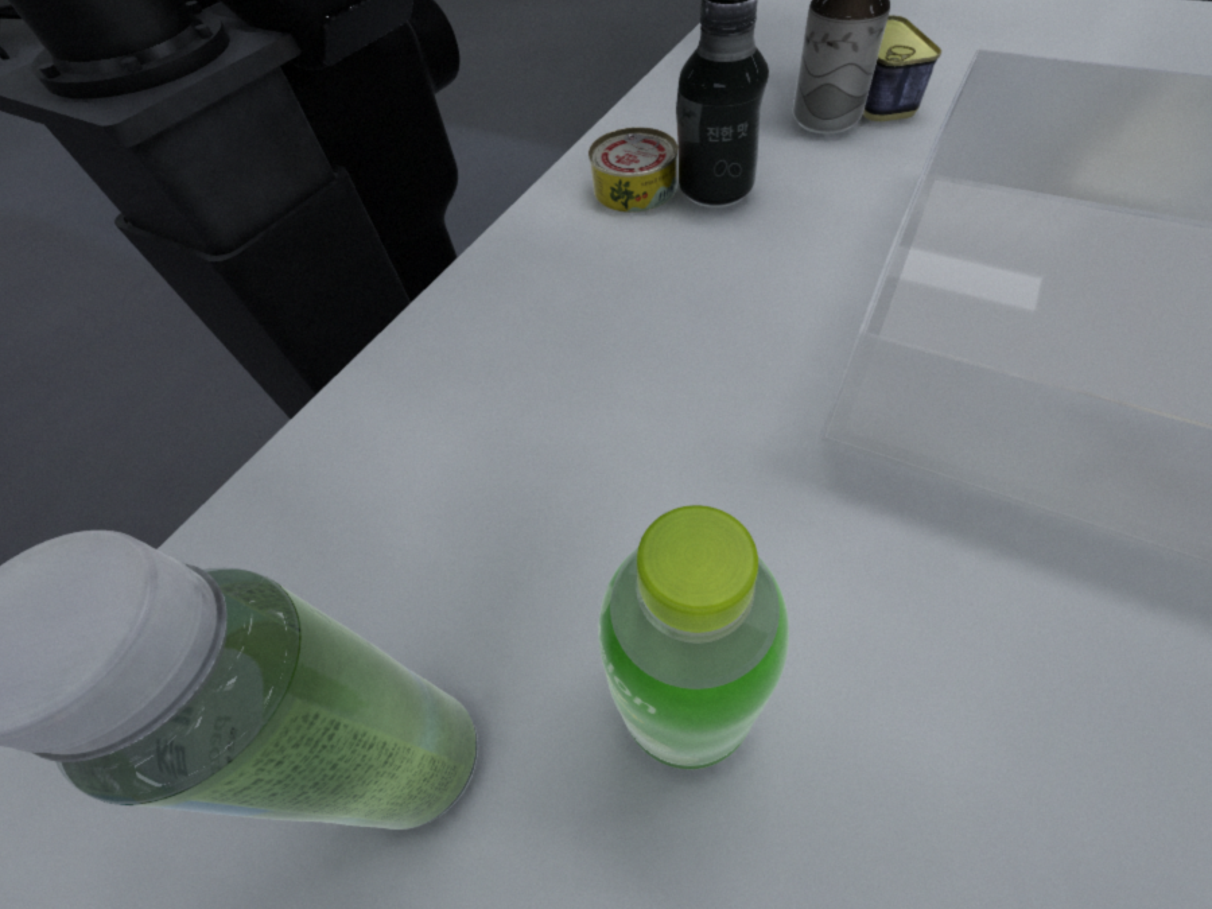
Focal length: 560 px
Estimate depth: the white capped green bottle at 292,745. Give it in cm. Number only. 13.5
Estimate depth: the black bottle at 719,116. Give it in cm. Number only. 41.2
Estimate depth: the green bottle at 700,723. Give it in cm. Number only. 16.1
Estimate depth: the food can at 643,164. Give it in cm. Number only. 46.4
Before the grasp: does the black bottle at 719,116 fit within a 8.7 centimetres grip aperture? yep
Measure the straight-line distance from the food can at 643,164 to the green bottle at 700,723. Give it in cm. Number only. 45.7
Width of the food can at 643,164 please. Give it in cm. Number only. 7.2
